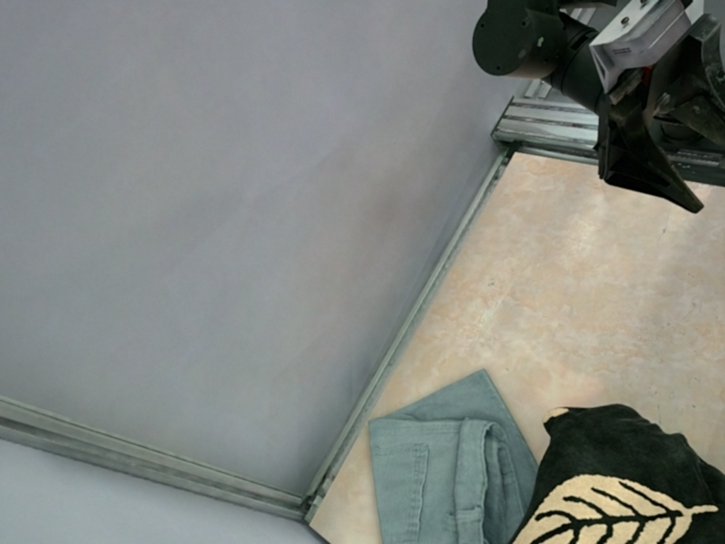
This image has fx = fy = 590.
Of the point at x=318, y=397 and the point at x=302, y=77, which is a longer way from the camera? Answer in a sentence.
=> Checking the point at x=318, y=397 against the point at x=302, y=77, the farther from the camera turns out to be the point at x=318, y=397.
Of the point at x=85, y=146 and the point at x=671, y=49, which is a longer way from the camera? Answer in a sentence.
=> Checking the point at x=85, y=146 against the point at x=671, y=49, the farther from the camera turns out to be the point at x=85, y=146.
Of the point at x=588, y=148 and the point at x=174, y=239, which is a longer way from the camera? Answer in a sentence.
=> Checking the point at x=588, y=148 against the point at x=174, y=239, the farther from the camera turns out to be the point at x=588, y=148.
